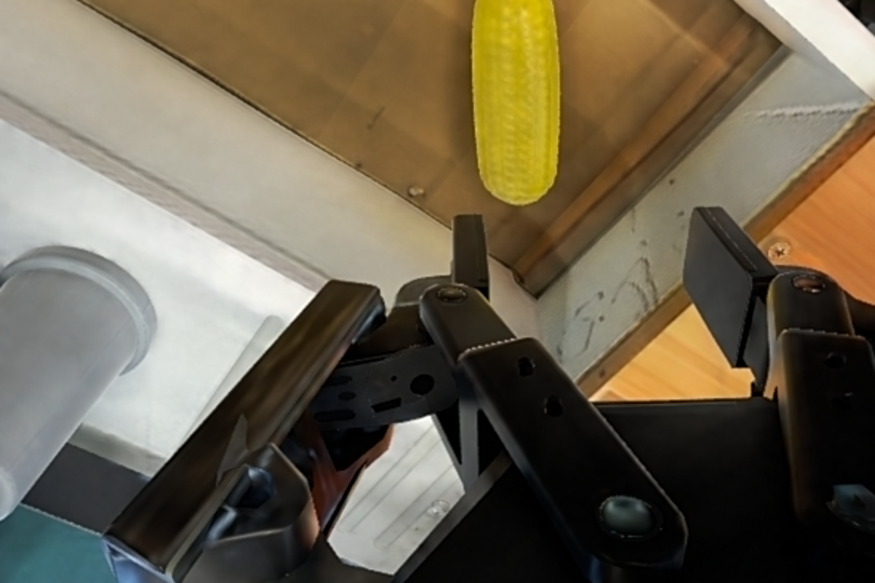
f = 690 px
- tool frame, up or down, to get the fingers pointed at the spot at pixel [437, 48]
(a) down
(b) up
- b
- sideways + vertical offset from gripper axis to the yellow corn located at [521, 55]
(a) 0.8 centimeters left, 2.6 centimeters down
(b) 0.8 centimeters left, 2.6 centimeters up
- b
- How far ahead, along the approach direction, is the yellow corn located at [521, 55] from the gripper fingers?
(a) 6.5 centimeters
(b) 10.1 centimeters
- b
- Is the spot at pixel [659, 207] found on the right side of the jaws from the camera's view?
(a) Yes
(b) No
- a
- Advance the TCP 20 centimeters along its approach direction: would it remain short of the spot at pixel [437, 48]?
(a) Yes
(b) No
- b
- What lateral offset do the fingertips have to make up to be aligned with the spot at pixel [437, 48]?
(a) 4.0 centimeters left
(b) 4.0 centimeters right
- a
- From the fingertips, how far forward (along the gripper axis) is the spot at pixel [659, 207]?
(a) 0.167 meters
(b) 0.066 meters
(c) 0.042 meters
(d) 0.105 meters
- d
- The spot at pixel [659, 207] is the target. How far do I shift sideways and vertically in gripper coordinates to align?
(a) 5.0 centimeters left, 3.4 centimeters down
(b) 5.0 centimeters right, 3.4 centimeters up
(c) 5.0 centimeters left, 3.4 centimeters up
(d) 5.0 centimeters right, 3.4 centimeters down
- d
